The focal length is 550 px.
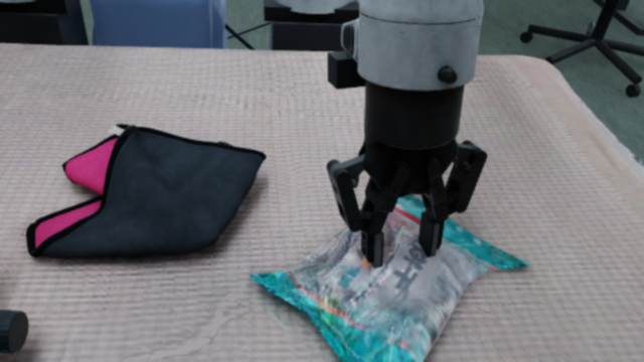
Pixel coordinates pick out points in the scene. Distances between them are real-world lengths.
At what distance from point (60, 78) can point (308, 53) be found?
361 millimetres

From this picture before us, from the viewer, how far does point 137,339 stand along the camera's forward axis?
0.443 m

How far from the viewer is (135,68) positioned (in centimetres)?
79.0

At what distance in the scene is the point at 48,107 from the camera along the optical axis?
0.696 meters

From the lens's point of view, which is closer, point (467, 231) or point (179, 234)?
point (179, 234)

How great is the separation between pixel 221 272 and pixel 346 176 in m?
0.159

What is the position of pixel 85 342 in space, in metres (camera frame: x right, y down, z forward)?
(-0.188, 0.128, 0.437)

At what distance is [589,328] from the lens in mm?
486

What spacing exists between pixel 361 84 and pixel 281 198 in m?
0.176

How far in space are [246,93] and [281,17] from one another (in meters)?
0.267

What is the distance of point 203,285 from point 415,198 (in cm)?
23.9

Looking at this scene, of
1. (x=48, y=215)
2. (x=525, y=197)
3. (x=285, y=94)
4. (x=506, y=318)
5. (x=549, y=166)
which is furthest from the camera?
(x=285, y=94)

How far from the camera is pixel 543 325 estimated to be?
1.592 feet

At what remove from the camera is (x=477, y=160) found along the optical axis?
0.463m

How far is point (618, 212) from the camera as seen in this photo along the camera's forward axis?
617 millimetres

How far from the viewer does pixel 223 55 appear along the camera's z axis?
33.22 inches

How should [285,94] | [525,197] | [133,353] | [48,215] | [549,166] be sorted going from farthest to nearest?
[285,94]
[549,166]
[525,197]
[48,215]
[133,353]

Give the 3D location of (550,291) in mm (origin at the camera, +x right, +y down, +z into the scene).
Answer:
(215, 103, 517)

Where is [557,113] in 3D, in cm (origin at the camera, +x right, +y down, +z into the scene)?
(33.6, -9.7, 78.4)

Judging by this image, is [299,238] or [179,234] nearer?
[179,234]

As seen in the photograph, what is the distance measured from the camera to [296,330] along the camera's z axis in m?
0.461

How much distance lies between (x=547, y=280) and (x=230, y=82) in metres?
0.487
